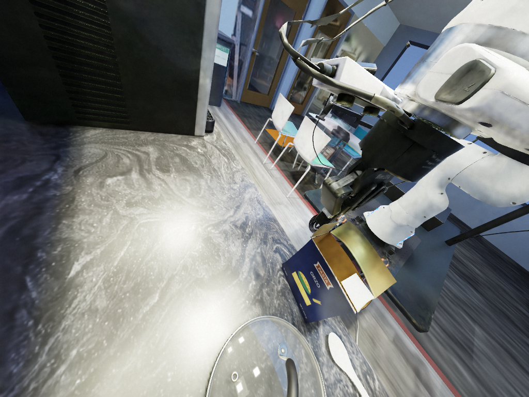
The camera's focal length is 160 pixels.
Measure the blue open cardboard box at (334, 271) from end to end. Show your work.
Physical size ≈ 17.2 cm
Edges: (295, 299), (372, 246)
Size in pixels = √((372 − 295)² + (299 − 246)²) = 93 px
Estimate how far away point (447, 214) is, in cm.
102.7
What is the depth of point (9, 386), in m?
0.158
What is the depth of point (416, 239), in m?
0.821
